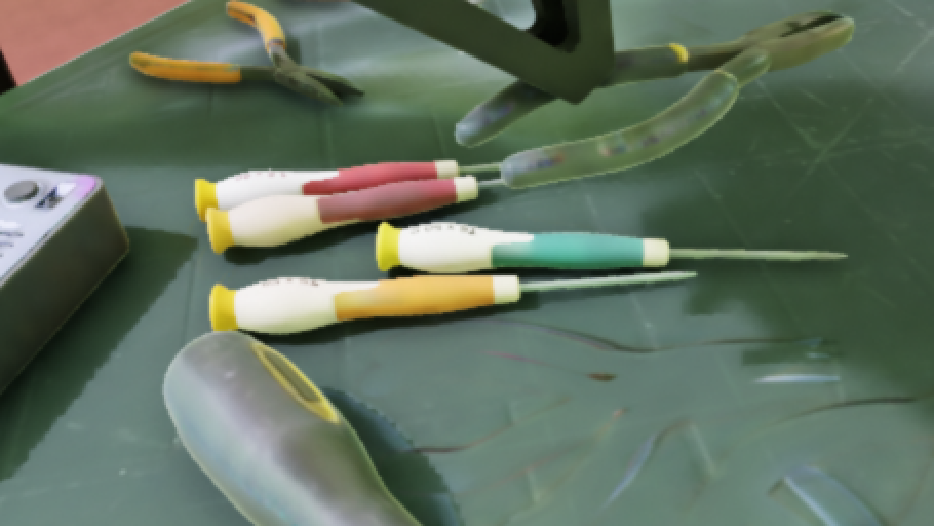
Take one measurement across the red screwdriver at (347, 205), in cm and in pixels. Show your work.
Physical span ≈ 8.5 cm
Opposite edges: (209, 233), (476, 181)
Span in the image = √((476 − 209)² + (233 − 181)²) = 272 px
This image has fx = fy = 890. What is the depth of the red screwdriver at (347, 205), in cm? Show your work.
Distance from the camera = focal length × physical span / span in the image = 890 × 8.5 / 272 = 27.8 cm
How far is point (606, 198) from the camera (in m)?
0.29
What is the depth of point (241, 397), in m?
0.20
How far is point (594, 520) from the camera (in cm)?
20.1
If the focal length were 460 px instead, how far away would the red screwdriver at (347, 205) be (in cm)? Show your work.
Distance from the camera = focal length × physical span / span in the image = 460 × 8.5 / 272 = 14.4 cm
